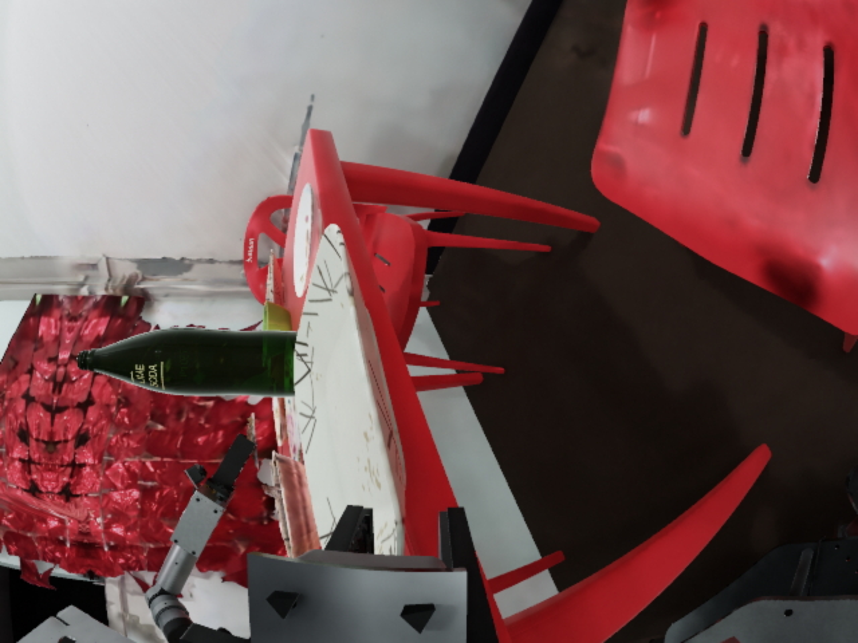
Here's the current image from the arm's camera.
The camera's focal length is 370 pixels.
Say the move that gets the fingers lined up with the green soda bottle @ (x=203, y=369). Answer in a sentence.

To aim the arm at the green soda bottle @ (x=203, y=369), jog it 22.3 cm left and 3.7 cm up.

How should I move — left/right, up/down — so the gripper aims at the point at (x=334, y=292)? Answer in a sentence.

For the TCP to aim directly at the point at (x=334, y=292), the required in-plane correction is 5.7 cm left and 10.6 cm up.

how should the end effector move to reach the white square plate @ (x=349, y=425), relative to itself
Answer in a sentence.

Along the gripper's own axes, the white square plate @ (x=349, y=425) is offset from the fingertips by 4.7 cm left, 1.3 cm up and 12.1 cm forward.

